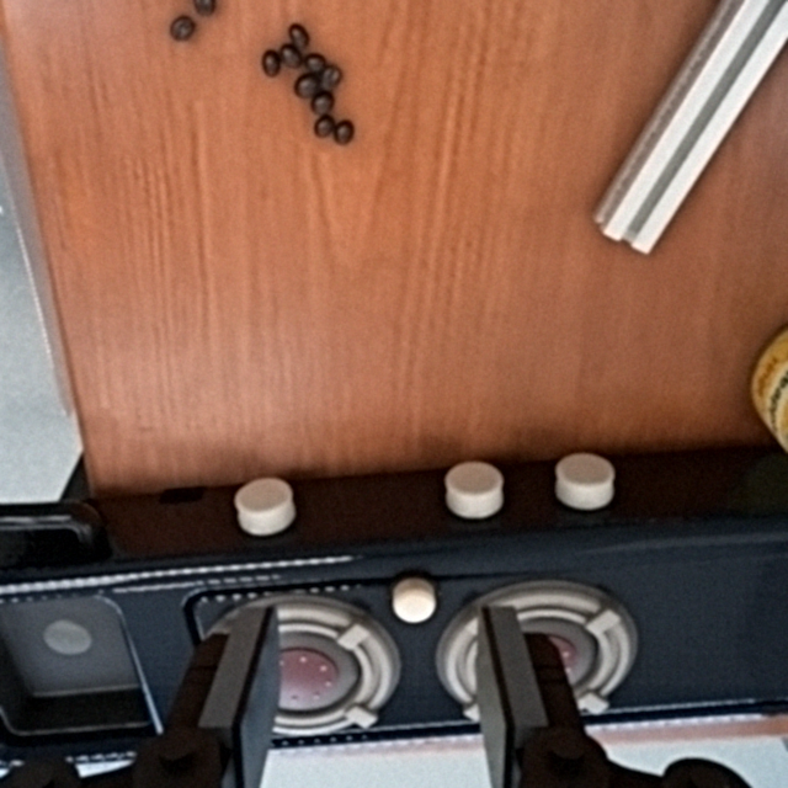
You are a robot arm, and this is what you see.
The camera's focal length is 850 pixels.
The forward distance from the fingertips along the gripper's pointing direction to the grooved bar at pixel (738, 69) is 19.1 centimetres.
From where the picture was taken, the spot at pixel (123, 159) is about 33.7 centimetres away.
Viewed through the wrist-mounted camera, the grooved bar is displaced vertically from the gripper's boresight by 11.6 centimetres up.
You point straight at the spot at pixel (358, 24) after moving 1.0 centimetres left and 13.2 centimetres up.
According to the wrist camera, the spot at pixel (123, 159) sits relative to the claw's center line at 8.4 centimetres up.
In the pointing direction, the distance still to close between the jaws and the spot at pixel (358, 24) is 20.1 centimetres.
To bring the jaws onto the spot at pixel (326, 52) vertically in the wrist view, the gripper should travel 12.2 centimetres up.
